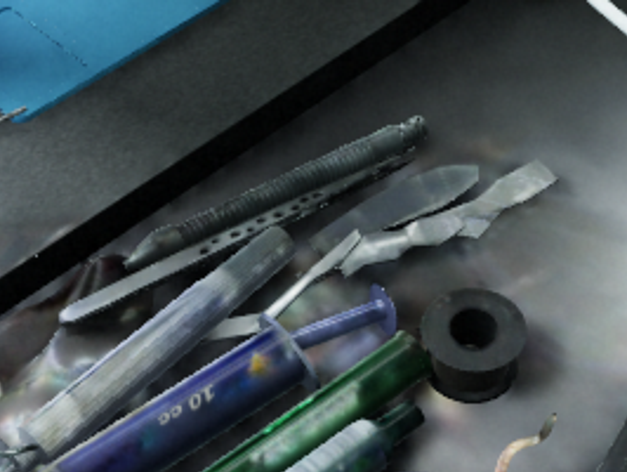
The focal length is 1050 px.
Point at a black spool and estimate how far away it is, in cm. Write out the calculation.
Position in the image: (470, 329)
Endpoints: (454, 400), (483, 290)
Size in the image = √((483 − 454)² + (400 − 290)²) = 114 px
True size ≈ 3.4 cm
Distance = focal length × true size ÷ size in the image = 1050 × 3.4 ÷ 114 = 31.3 cm
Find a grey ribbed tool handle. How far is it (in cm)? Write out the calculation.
Position in the image: (260, 197)
Endpoints: (122, 262), (426, 125)
Size in the image = √((426 − 122)² + (262 − 125)²) = 333 px
True size ≈ 12.0 cm
Distance = focal length × true size ÷ size in the image = 1050 × 12.0 ÷ 333 = 37.8 cm
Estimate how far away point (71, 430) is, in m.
0.309
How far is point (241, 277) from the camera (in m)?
0.339
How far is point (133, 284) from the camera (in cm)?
34.6
